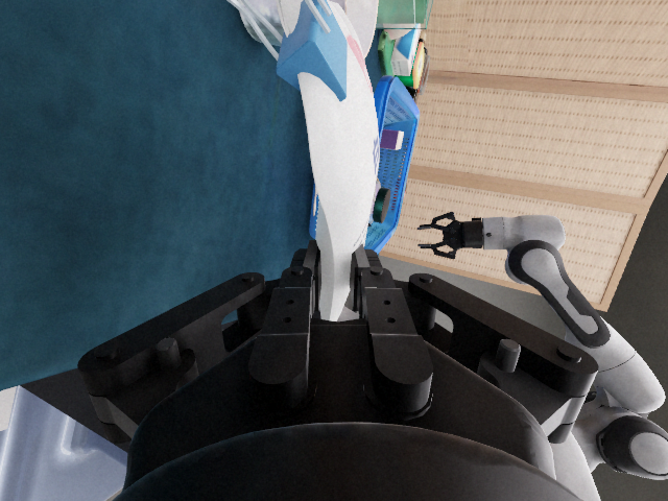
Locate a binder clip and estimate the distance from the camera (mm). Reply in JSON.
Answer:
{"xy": [317, 22], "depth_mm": 81}

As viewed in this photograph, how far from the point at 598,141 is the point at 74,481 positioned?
6.608ft

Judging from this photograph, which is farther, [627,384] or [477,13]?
[477,13]

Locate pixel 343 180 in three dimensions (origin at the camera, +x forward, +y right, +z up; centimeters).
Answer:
(9.7, 0.3, 2.3)

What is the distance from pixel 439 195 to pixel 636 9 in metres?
0.880

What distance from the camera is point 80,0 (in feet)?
0.486

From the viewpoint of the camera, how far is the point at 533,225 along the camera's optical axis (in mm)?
721

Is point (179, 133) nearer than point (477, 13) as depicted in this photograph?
Yes

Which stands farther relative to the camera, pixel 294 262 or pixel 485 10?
pixel 485 10

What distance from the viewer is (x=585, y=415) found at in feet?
2.183

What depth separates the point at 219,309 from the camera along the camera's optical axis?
3.72 inches

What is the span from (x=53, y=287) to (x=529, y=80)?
1.669m

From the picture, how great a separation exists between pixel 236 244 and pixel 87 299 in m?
0.144

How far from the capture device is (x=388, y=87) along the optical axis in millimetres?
347

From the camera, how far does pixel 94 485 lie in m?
0.634

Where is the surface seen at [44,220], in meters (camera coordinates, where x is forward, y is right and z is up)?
(0.156, -0.154, 0.016)

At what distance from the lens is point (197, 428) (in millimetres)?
57

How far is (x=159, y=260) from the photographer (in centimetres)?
22.9
